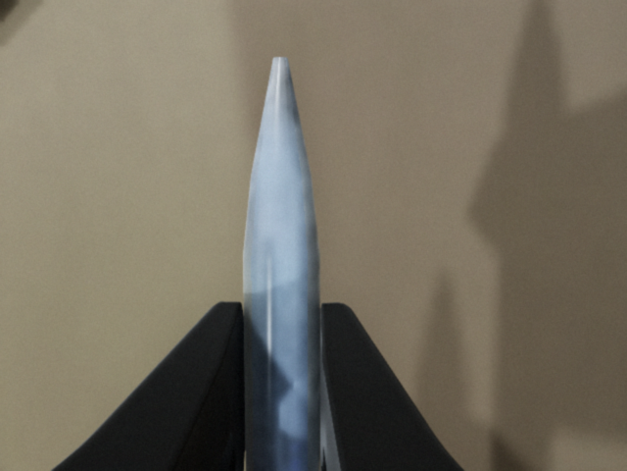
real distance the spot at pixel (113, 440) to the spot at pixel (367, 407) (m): 0.019
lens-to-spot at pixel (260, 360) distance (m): 0.078
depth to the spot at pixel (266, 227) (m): 0.076
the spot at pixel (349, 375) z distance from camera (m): 0.060
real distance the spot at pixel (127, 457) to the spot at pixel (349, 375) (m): 0.020
